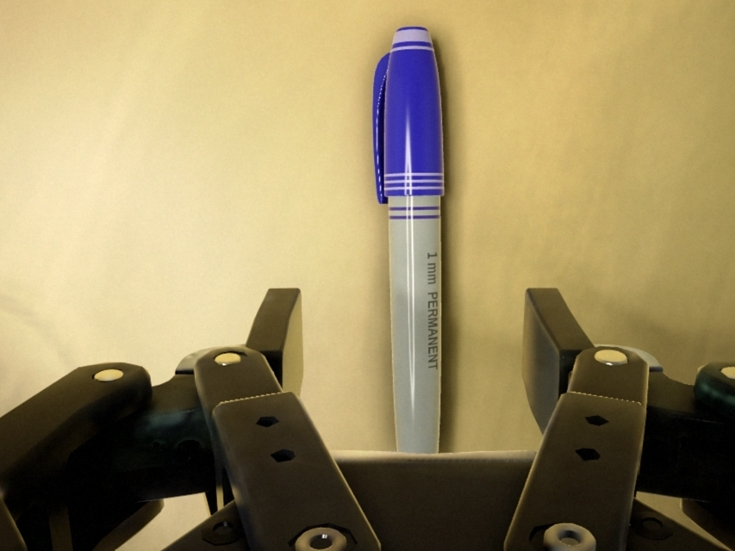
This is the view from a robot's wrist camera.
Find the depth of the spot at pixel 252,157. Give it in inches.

10.1 inches.

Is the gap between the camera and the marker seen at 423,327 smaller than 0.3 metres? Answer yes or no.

Yes.

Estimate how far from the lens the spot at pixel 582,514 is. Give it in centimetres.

8.7 centimetres.

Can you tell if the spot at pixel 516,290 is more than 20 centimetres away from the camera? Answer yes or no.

Yes.

